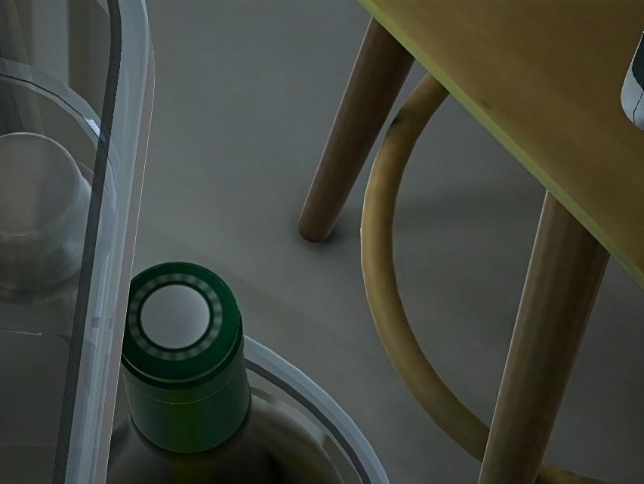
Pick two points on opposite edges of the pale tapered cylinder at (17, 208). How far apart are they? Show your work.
Real span ~ 3.9 cm
Endpoints: (5, 302), (28, 132)
Span in the image = sqrt((28 - 5)**2 + (302 - 132)**2) = 172 px
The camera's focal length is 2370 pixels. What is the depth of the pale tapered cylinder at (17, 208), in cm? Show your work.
Distance from the camera = focal length * real span / span in the image = 2370 * 3.9 / 172 = 53.7 cm
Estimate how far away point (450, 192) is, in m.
1.538
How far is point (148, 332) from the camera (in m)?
0.502
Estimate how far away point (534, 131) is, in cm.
88.9
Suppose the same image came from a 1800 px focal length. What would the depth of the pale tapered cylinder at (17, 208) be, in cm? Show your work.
Distance from the camera = focal length * real span / span in the image = 1800 * 3.9 / 172 = 40.8 cm
